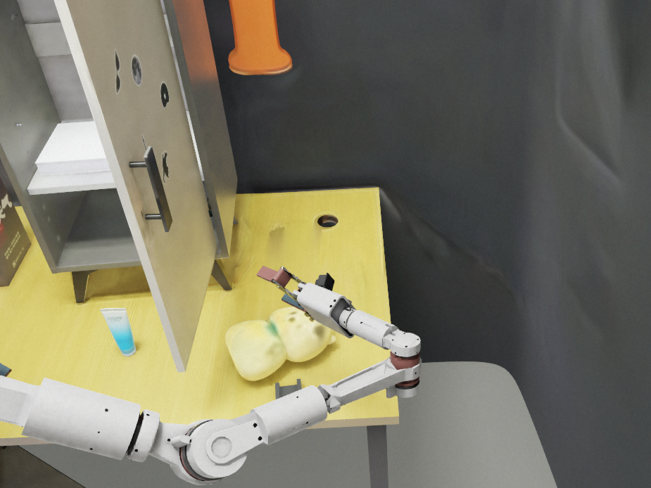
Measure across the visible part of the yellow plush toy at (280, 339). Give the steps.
Real size ≈ 10.4 cm
Endpoints: (270, 314), (288, 359)
Size in the image = √((288 - 270)² + (359 - 314)²) = 48 px
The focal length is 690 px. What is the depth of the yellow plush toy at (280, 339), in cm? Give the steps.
Distance from the camera = focal length × real size / size in the image = 690 × 10.4 / 48 = 149.5 cm
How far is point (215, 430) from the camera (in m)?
0.800
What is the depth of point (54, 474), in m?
1.689
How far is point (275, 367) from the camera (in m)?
1.406
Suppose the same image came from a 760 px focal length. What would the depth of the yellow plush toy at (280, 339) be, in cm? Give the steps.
Distance from the camera = focal length × real size / size in the image = 760 × 10.4 / 48 = 164.7 cm
